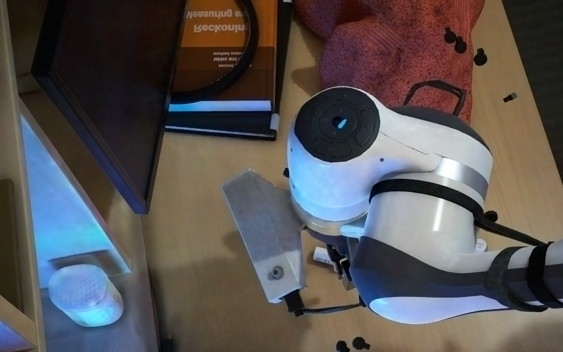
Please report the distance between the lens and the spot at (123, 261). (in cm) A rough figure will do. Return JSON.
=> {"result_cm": 112}
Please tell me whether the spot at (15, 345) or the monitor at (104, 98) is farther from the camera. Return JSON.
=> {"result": "monitor at (104, 98)"}
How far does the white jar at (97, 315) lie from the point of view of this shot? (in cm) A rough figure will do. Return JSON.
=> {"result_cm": 109}
